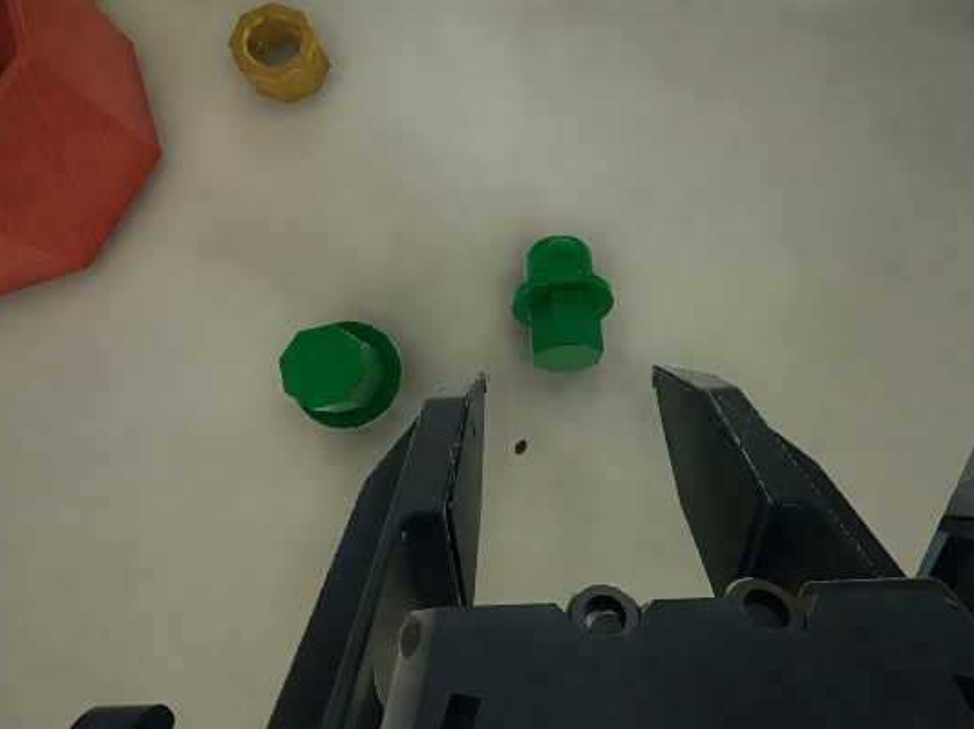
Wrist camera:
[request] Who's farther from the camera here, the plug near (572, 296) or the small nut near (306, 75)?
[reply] The small nut is the more distant one.
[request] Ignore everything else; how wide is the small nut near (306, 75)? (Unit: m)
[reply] Looks like 0.023 metres.
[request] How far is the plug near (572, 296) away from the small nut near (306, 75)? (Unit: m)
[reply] Estimated: 0.102 metres.
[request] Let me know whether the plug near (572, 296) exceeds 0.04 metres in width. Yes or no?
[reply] no
